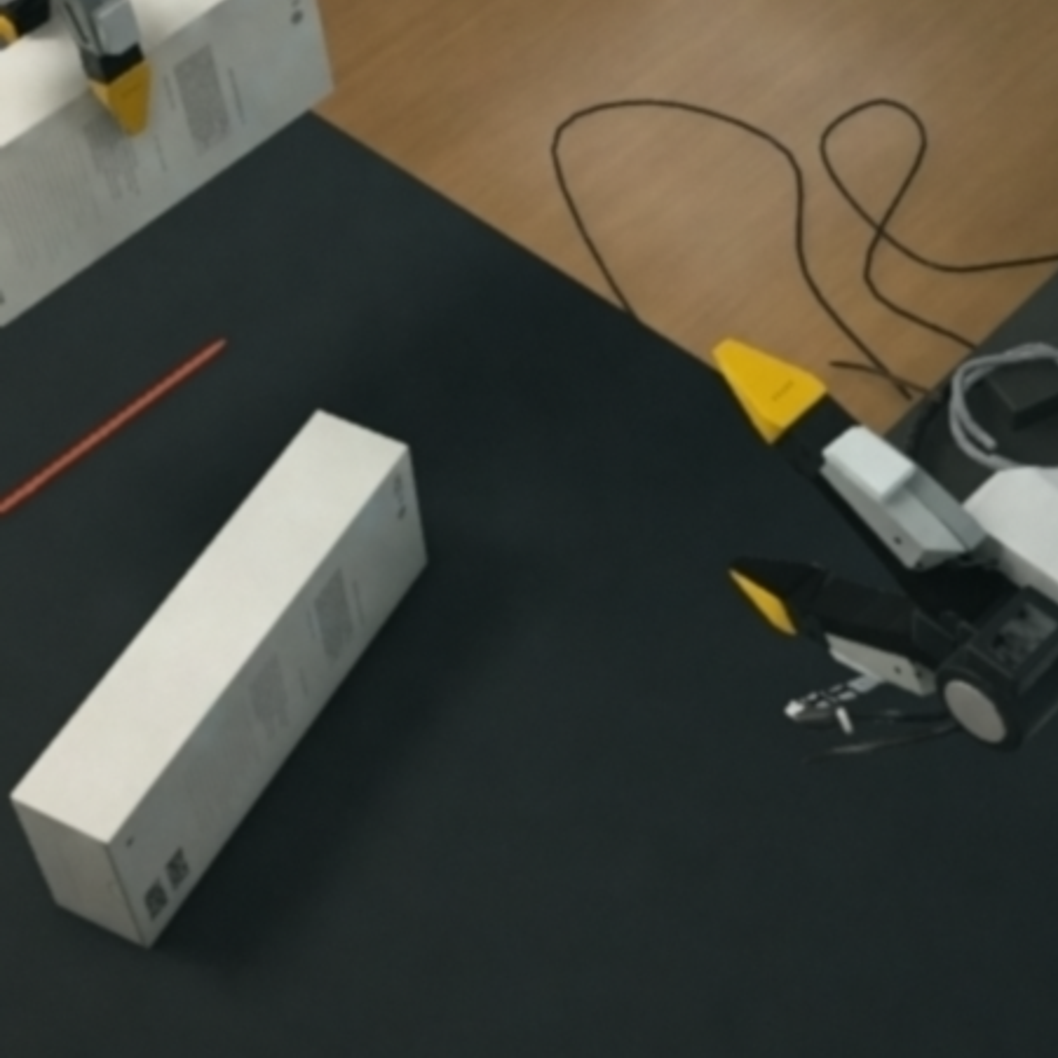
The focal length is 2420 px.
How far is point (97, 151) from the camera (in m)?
1.303
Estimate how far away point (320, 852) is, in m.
1.308
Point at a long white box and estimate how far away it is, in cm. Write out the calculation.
Position in the image: (148, 740)
Opposite edges: (57, 902), (391, 439)
Apparent size = √((391 − 57)² + (902 − 439)²) = 571 px
Physical size ≈ 30.0 cm
Depth = focal length × physical size / apparent size = 2420 × 30.0 / 571 = 127.1 cm
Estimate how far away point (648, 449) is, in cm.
149.3
